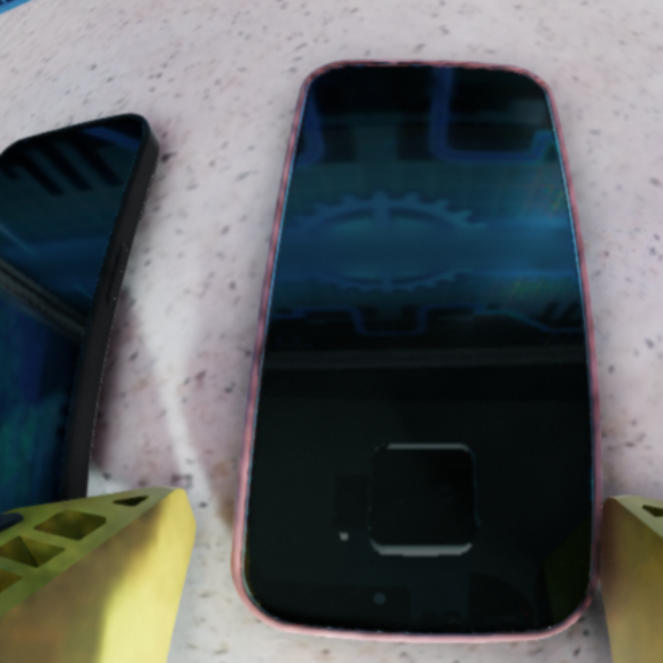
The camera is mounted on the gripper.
Operator: Please report the distance between the lens and the black phone case at column 79, row 481. Give it in millimetres.
Robot: approximately 103 mm
Operator: Give the depth of the surface at column 498, row 163 relative to the camera. Give it in millimetres.
Robot: approximately 111 mm
Operator: How far away does the red phone case at column 274, row 232 sit from the point where this was shot? Give it in millimetres.
Robot: approximately 111 mm
Operator: Compared with the surface at column 97, row 108, is the surface at column 265, row 246 farther from the camera?
Robot: no
Operator: From the camera, how far is the surface at column 153, row 443? Give it in millimetres.
Robot: approximately 110 mm
Operator: Depth to the surface at column 408, row 369, please. Give it in millimetres.
Robot: approximately 97 mm
